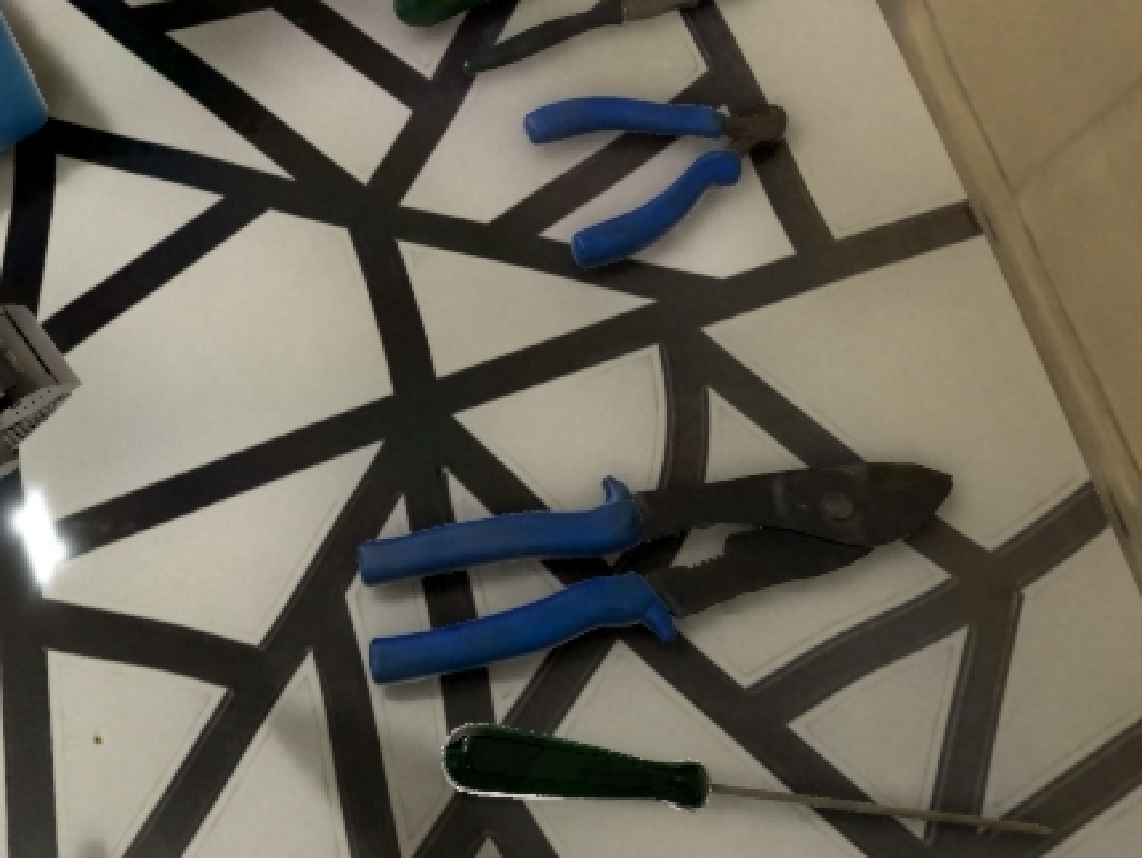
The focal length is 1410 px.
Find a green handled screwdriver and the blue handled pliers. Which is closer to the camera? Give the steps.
Green handled screwdriver: pixel (683, 787), depth ≈ 51.2 cm
Blue handled pliers: pixel (861, 506), depth ≈ 56.8 cm
Compare the depths: 51.2 < 56.8
Closer to the camera: green handled screwdriver
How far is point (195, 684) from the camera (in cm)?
54.0
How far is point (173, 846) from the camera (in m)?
0.51
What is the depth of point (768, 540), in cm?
56.4
